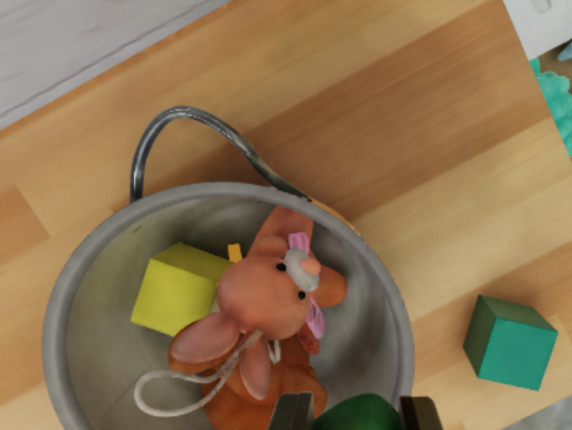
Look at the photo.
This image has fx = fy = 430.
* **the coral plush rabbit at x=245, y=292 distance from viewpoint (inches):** 6.1
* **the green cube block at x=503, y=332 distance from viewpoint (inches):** 6.8
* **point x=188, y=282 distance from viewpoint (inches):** 7.5
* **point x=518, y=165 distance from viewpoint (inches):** 7.4
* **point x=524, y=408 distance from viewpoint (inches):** 8.1
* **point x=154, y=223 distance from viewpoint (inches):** 7.4
